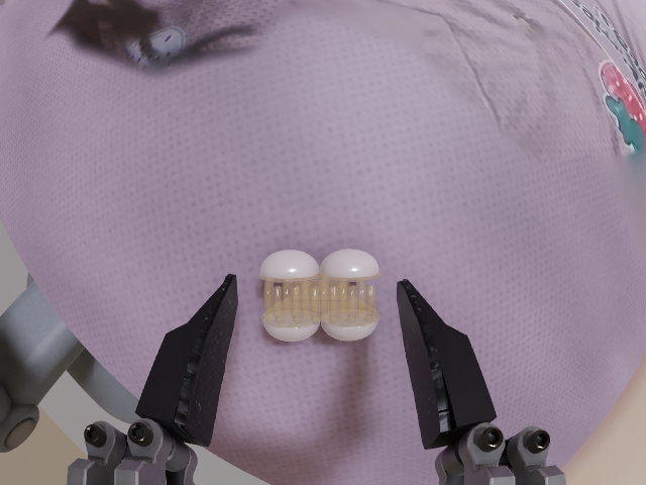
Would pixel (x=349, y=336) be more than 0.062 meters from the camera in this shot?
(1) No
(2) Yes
2
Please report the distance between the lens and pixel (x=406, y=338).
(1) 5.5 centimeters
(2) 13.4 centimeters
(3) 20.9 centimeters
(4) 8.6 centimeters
4
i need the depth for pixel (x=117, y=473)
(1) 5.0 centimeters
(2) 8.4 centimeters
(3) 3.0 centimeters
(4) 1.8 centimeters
3
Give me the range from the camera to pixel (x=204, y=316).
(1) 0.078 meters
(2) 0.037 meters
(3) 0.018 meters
1
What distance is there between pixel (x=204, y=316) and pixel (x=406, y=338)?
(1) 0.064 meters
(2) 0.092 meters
1
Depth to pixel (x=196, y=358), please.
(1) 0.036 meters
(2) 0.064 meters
2
